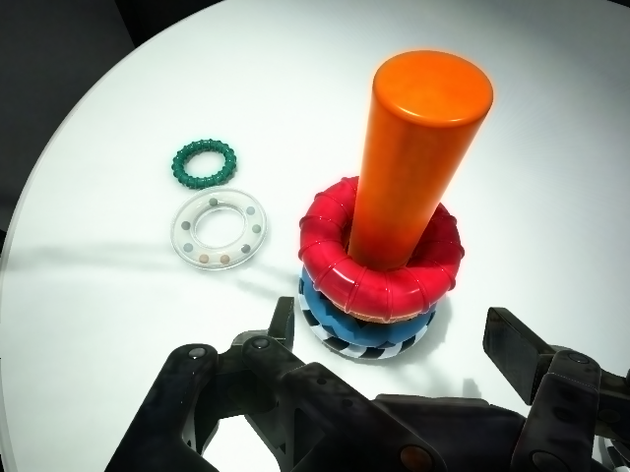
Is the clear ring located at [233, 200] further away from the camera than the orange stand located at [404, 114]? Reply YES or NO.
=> YES
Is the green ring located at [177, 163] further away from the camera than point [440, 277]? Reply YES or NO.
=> YES
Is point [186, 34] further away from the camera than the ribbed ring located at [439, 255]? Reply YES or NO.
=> YES
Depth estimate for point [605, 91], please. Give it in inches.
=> ~16.6 in
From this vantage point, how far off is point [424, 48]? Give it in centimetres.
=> ~46.8 cm
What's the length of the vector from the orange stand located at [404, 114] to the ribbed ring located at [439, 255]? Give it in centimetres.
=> ~9.7 cm
